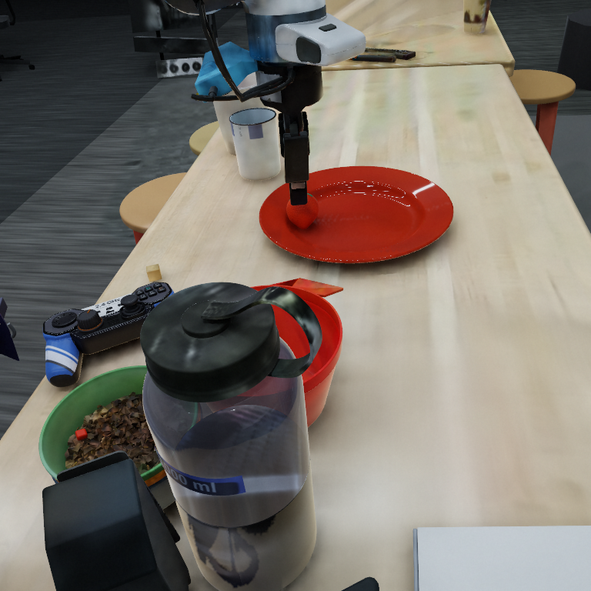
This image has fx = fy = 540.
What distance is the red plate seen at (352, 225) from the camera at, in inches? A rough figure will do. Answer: Roughly 29 inches from the viewpoint.
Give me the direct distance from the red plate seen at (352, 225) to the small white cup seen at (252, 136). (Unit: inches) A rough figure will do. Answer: The distance is about 9 inches.
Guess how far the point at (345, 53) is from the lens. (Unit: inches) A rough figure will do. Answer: Somewhere near 22 inches.
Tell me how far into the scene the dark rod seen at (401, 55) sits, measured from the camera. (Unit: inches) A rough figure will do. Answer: Somewhere near 53 inches.
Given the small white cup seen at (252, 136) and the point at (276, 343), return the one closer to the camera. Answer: The point at (276, 343), I think.
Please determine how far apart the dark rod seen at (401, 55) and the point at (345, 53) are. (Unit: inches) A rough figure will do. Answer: It comes to 35 inches.
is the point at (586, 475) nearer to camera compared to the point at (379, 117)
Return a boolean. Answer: True
